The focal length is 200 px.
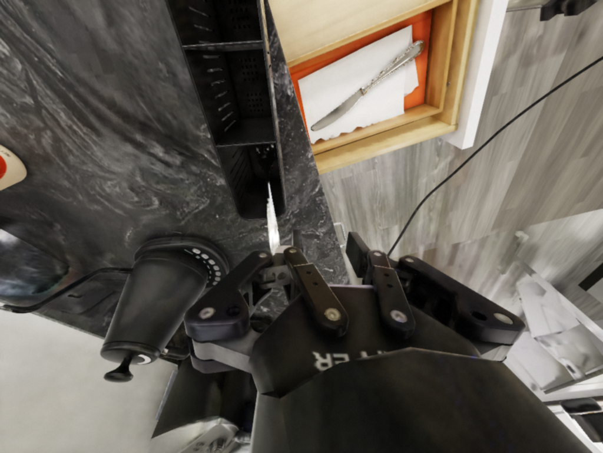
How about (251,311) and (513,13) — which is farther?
(513,13)

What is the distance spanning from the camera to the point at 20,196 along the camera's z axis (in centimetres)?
33.4

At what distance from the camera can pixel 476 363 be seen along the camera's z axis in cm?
4.0

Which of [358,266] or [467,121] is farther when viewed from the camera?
[467,121]

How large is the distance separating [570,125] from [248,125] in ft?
6.33

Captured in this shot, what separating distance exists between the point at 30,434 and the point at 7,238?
1.186 ft

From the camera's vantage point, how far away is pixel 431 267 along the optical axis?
0.12 m

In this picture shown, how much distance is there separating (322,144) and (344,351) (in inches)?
16.03

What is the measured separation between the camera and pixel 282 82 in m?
0.25

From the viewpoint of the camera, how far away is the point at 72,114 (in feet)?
0.86

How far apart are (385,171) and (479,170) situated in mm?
639

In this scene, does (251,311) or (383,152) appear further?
(383,152)

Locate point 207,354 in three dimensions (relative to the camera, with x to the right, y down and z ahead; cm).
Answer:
(-3.6, 4.9, 7.6)

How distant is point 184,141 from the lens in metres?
0.29

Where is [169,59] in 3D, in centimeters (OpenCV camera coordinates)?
(-15.5, -19.5, 23.1)

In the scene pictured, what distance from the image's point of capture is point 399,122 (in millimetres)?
373

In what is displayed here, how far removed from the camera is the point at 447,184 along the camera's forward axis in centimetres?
136.7
